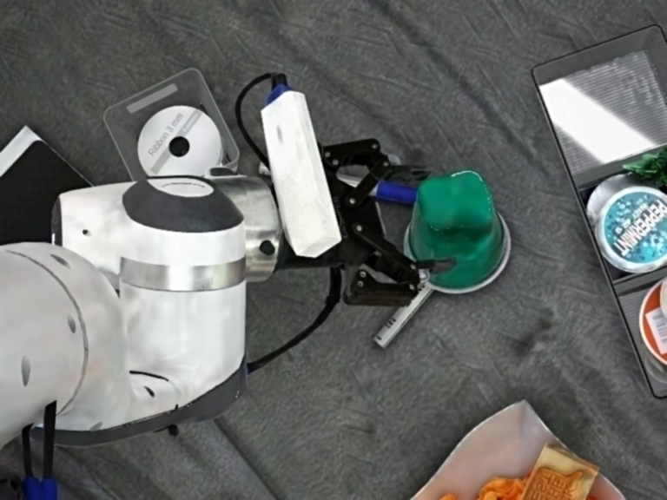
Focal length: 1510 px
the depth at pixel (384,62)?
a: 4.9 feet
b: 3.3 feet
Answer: a: 4.9 feet
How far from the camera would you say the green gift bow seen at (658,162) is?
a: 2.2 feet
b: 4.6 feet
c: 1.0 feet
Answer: b: 4.6 feet
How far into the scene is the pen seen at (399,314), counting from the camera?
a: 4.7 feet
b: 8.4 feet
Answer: a: 4.7 feet
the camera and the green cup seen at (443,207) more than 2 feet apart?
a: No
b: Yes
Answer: b: Yes
